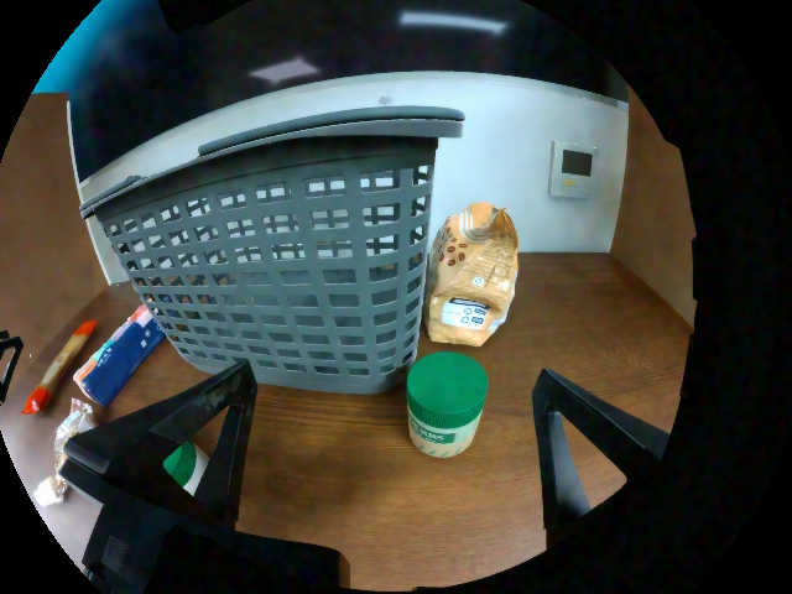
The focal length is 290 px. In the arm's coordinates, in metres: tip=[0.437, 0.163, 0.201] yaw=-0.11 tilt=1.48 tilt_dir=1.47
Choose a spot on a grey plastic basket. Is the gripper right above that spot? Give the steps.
Grey plastic basket: pixel (267, 321)
Spot straight below the gripper: (406, 507)
Gap right in the image ≈ -0.202 m
Gap up in the image ≈ 0.244 m
Image right, in the arm's axes = (cos(yaw), sin(yaw)) = (cos(-0.11), sin(-0.11)) = (0.994, -0.110)
Image up, in the arm's axes = (-sin(yaw), cos(yaw)) = (0.110, 0.994)
Move = gap right × image right + gap up × image up = -0.202 × (0.994, -0.110) + 0.244 × (0.110, 0.994) = (-0.174, 0.265) m
New position = tip + move = (0.437, 0.163) + (-0.174, 0.265) = (0.263, 0.428) m
Distance to move = √((-0.174)² + 0.265²) = 0.317 m
Lined up (within 0.02 m)? 0.317 ≥ 0.02, so no
